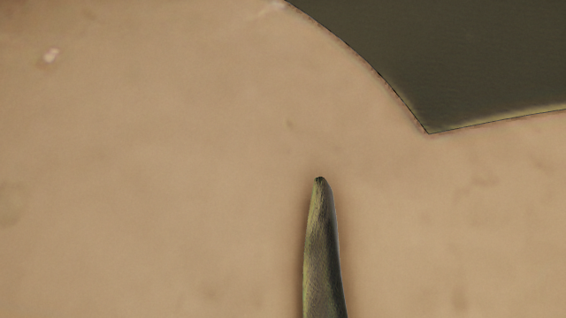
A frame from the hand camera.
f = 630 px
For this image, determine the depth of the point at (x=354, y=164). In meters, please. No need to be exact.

I'd estimate 0.26 meters.

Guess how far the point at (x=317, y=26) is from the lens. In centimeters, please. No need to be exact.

Approximately 28 centimeters.

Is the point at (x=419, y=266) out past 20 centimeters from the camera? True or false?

true

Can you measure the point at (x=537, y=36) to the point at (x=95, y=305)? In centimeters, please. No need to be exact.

Just about 22 centimeters.

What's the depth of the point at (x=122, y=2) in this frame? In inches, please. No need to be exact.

The depth is 11 inches.

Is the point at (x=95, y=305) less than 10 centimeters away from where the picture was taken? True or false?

false

